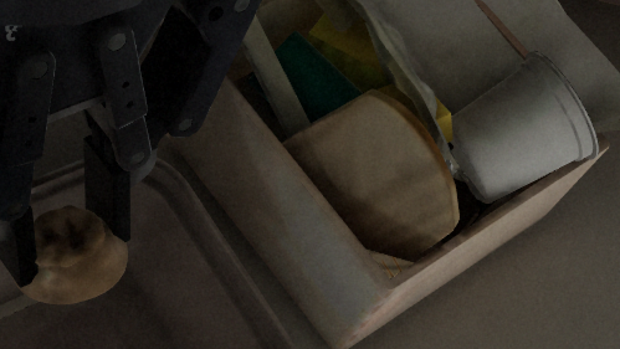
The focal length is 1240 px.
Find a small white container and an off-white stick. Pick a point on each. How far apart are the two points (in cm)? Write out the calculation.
Small white container: at (538, 96), depth ≈ 47.4 cm
Off-white stick: at (260, 56), depth ≈ 49.0 cm
Offset in the image plane ≈ 10.7 cm
Depth offset = 49.0 - 47.4 = 1.6 cm
Distance = sqrt(offset in the image plane^2 + depth offset^2) = sqrt(10.7^2 + 1.6^2) = 10.8 cm
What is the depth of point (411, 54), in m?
0.51
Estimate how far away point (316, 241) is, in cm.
47.4
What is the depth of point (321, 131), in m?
0.47
